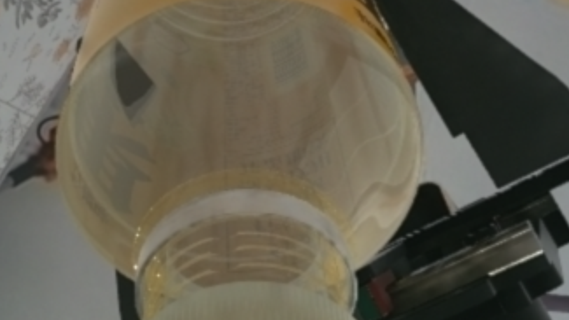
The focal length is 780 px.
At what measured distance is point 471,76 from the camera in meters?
0.158

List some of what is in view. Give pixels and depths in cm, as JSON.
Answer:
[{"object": "yellow bottle", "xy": [228, 77], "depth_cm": 11.2}]

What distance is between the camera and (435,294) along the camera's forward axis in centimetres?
16.7

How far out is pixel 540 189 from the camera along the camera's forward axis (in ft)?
0.665

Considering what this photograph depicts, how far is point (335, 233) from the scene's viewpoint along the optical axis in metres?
0.104

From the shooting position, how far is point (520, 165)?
0.155 meters

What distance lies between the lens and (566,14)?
69.1 centimetres

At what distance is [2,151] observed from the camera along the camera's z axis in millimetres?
534

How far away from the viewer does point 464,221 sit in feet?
0.683
